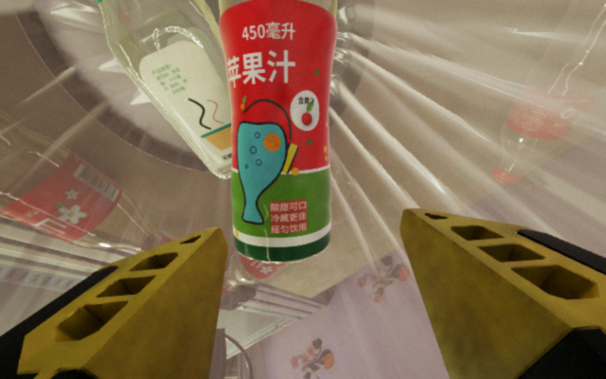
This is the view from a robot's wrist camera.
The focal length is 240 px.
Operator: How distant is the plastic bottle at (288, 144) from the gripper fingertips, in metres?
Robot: 0.043
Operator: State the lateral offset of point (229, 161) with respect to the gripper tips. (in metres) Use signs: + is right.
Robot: -0.055
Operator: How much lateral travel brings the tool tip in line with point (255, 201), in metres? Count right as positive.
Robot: -0.027
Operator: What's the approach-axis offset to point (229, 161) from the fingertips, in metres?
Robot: 0.085
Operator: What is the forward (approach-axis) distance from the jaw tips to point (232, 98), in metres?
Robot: 0.057
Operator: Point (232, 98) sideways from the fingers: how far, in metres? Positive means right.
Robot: -0.038
